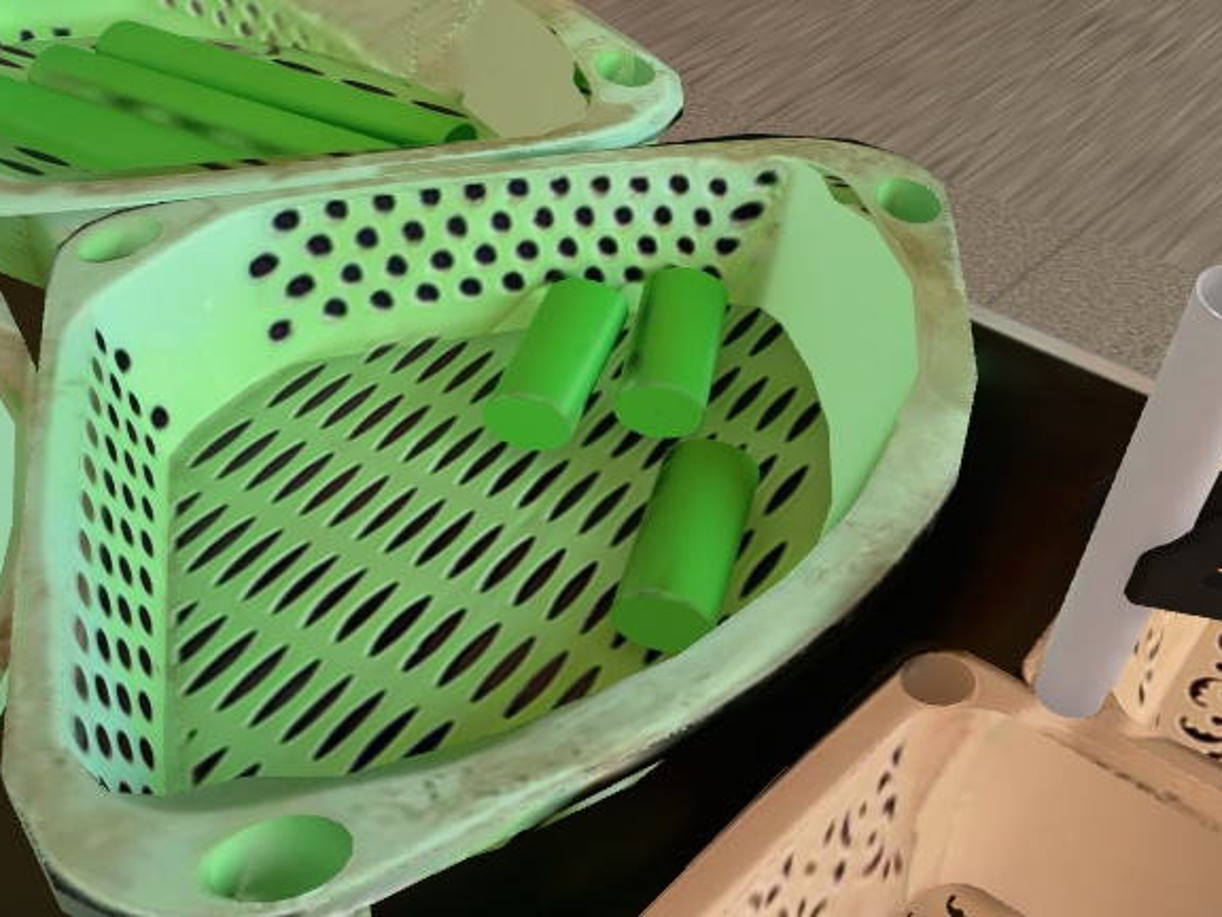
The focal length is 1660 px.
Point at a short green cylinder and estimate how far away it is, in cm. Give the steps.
Location: (654, 591)
Edges: (638, 529), (735, 561)
Size in pixels = √((735 - 638)² + (561 - 529)²) = 102 px
Physical size ≈ 3.1 cm
Depth = focal length · physical size / size in pixels = 1660 · 3.1 / 102 = 50.5 cm
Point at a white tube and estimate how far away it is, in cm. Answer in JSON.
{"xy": [1095, 652], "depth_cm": 38.2}
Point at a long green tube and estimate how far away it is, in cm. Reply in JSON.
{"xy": [121, 149], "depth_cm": 67.5}
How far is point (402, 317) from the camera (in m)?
0.60
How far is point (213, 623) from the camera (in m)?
0.49
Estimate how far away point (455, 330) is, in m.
0.61
